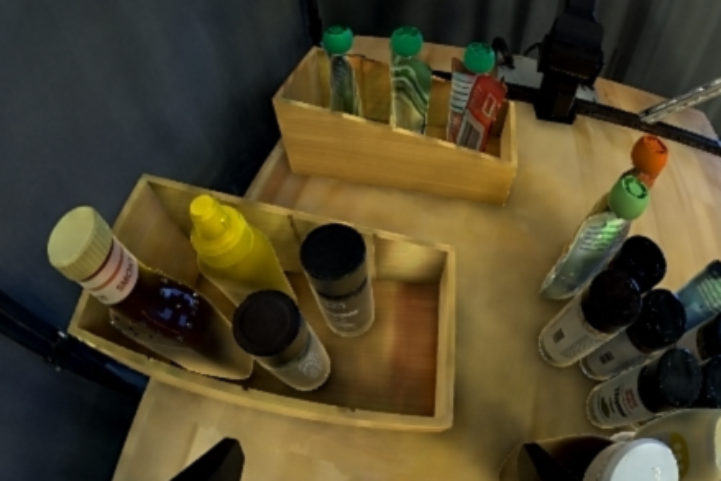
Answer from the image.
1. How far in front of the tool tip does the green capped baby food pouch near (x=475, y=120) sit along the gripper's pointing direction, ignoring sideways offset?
0.315 m
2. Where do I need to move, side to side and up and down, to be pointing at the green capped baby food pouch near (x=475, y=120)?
0.092 m right and 0.096 m up
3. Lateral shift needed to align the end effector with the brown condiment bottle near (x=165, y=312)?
0.129 m left
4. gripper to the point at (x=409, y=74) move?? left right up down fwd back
0.021 m right, 0.141 m up and 0.303 m forward
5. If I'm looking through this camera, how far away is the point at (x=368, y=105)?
0.478 m
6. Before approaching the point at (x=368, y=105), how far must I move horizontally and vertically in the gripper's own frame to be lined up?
0.028 m left and 0.115 m up
